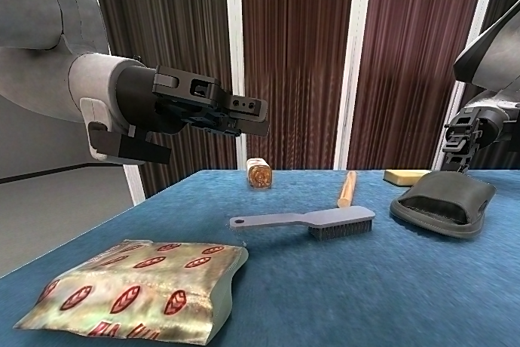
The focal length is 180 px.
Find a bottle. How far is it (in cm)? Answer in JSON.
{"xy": [259, 170], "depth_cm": 44.4}
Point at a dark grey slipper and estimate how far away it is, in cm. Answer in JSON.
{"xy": [469, 197], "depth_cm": 26.0}
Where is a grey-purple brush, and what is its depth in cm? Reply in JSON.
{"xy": [334, 221], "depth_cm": 23.8}
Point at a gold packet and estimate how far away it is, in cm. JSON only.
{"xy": [151, 290], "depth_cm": 12.9}
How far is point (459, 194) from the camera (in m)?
0.265
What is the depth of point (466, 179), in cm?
28.9
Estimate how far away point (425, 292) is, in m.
0.167
